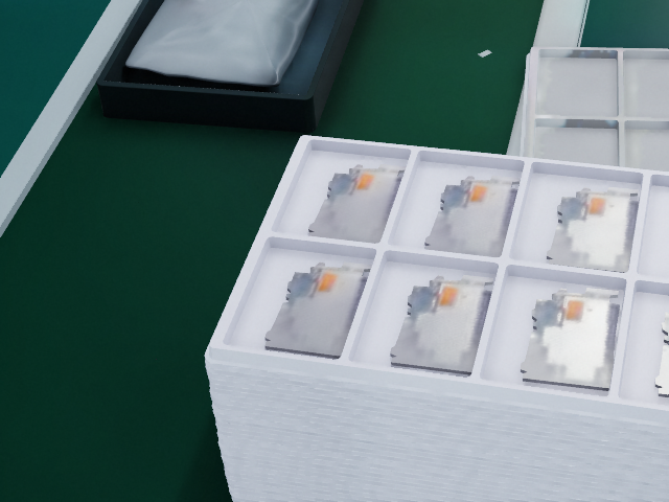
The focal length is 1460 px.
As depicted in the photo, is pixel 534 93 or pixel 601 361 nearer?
pixel 601 361

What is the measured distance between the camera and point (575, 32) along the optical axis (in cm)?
139.9

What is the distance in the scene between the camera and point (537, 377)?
842 millimetres

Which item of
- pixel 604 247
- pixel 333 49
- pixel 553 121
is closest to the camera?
pixel 604 247

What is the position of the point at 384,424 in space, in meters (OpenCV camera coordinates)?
(0.030, 0.104, 0.874)

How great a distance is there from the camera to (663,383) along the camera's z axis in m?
0.831

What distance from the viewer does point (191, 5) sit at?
1.441 metres

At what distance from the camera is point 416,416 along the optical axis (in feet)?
2.820

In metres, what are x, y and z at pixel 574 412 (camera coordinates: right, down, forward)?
(0.136, 0.091, 0.824)

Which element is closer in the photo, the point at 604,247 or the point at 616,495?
the point at 616,495

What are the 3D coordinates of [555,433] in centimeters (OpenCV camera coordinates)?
(12.7, 10.5, 83.7)

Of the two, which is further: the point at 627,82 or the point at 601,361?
the point at 627,82

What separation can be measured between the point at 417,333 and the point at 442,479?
95 millimetres

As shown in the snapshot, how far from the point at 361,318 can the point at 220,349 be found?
87mm

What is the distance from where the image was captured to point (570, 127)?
1.286 m

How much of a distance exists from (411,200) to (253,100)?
376 millimetres

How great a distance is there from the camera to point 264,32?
4.610 feet

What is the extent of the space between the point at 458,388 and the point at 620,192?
20.4 centimetres

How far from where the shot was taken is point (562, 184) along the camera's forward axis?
38.35 inches

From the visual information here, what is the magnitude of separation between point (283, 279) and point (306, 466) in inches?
4.68

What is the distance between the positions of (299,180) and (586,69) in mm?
454

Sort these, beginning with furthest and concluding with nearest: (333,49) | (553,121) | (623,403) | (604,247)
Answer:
(333,49) > (553,121) > (604,247) > (623,403)

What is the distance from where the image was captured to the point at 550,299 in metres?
0.893
